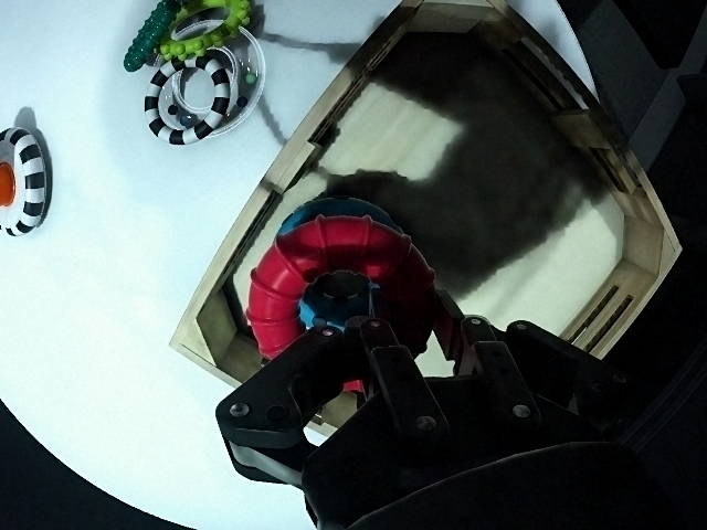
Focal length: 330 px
Which is the more distant of the striped ring at (161, 78) and the spot at (442, 455)? Tell me briefly. Answer: I think the striped ring at (161, 78).
Given the spot at (539, 254) and the red ring at (278, 292), return the one farther from the camera. Tell me briefly. Answer: That would be the spot at (539, 254).
Compute the depth of the dark green ring at (143, 49) in camera coordinates. Answer in centimetres. Tell me briefly. Answer: Approximately 14 cm.
Depth check: is the spot at (99, 307) in front of the spot at (291, 103) from the camera's point of view? Answer: nope
I wonder if the spot at (137, 266) is further away from the camera than the spot at (441, 516). Answer: yep
Measure how far the spot at (308, 525) and the spot at (137, 266) are from each other. Answer in centimetres. Tell me briefly. Answer: They're about 41 cm apart.
How far is the spot at (308, 525) from me, looking through this camera in centimetres? Tell me briefly. Answer: Estimated at 37 cm.
